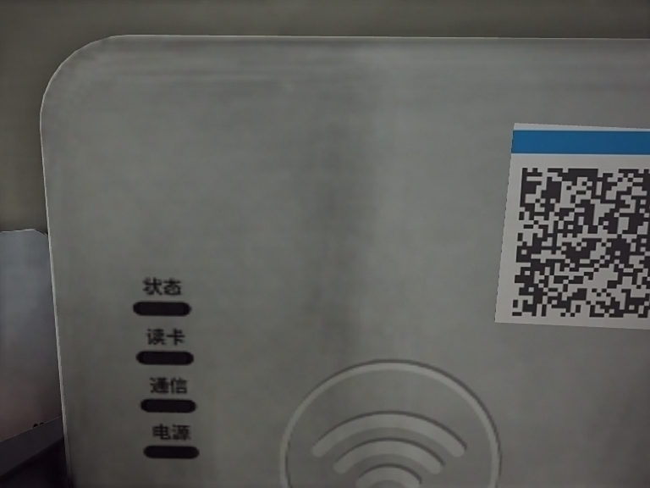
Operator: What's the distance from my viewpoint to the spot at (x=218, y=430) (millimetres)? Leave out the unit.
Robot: 84
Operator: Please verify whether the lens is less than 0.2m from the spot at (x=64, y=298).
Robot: yes
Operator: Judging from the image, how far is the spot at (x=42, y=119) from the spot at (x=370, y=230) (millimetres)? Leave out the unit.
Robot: 39
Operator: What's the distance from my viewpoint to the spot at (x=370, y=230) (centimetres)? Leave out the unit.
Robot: 7.9
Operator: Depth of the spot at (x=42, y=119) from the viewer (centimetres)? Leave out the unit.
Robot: 7.9
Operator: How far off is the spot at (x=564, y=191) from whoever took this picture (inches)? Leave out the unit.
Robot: 3.0
